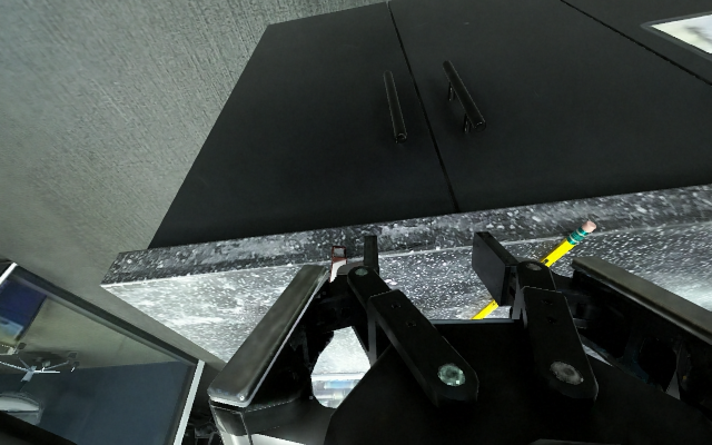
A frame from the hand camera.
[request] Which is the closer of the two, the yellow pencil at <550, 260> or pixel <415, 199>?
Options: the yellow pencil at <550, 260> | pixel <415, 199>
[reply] the yellow pencil at <550, 260>
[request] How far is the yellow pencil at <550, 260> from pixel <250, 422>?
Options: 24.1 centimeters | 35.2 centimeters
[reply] 24.1 centimeters
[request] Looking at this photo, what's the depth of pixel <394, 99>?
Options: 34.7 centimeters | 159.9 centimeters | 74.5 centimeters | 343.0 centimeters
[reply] 34.7 centimeters
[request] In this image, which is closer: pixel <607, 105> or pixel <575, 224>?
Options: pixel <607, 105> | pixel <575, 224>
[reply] pixel <575, 224>
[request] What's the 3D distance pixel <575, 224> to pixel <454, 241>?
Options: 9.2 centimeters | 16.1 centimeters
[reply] 9.2 centimeters
